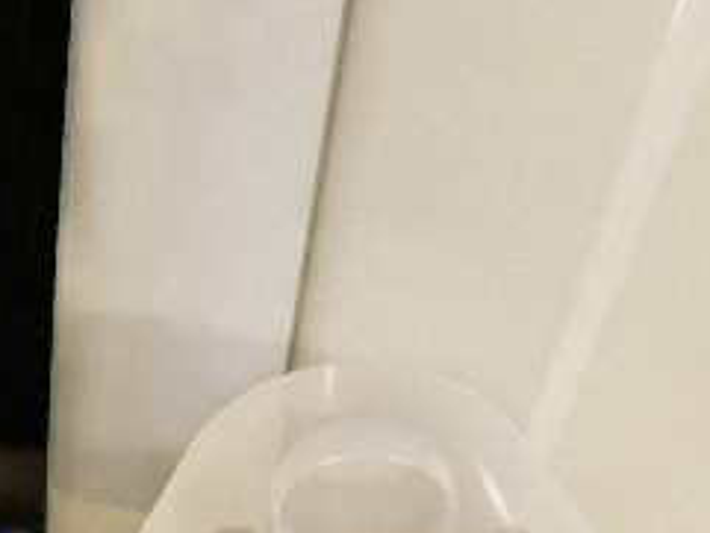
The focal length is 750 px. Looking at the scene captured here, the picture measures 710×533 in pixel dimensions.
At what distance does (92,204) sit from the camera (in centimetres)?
11.7

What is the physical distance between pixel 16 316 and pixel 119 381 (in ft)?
3.998

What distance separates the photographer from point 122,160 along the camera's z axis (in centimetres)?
11.5

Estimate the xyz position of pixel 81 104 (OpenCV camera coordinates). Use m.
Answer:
(-0.040, -0.022, 0.113)

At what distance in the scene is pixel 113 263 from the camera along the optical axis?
0.120 meters

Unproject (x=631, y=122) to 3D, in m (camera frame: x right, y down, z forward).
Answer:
(0.039, -0.019, 0.111)

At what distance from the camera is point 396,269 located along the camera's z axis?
0.118 metres

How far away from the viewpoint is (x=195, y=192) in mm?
115

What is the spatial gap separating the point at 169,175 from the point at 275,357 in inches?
1.32

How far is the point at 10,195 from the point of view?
1.157m

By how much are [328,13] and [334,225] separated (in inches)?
1.13

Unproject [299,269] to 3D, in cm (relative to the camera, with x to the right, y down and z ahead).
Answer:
(-0.9, 0.1, 11.9)

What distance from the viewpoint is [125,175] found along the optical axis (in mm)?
115

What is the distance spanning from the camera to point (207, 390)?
0.417 feet

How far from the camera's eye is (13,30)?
1079mm
